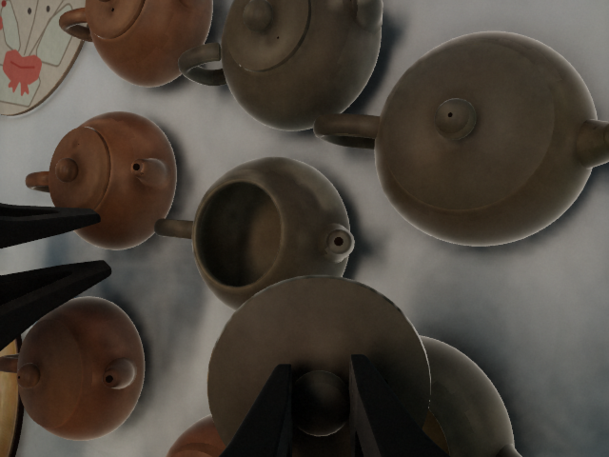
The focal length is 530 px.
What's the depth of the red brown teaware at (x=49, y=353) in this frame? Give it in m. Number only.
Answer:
0.283
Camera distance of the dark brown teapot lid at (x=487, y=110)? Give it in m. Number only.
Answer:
0.175
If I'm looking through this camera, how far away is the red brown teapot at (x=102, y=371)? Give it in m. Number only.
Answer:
0.279
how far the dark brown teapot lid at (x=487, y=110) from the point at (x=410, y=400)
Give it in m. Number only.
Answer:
0.103
